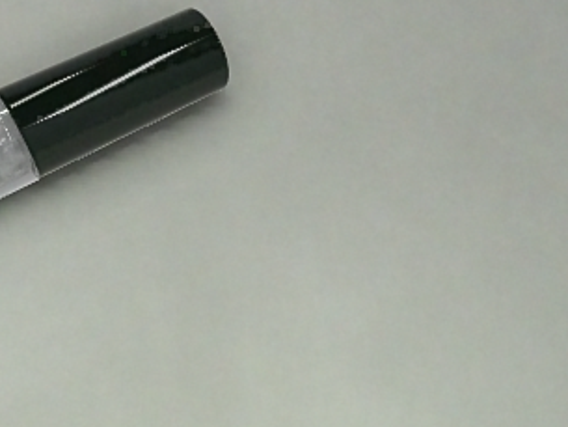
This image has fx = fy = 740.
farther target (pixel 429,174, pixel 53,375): Pixel 429,174
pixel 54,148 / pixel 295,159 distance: 3.9 centimeters
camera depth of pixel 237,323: 11.2 centimeters
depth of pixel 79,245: 11.1 centimeters
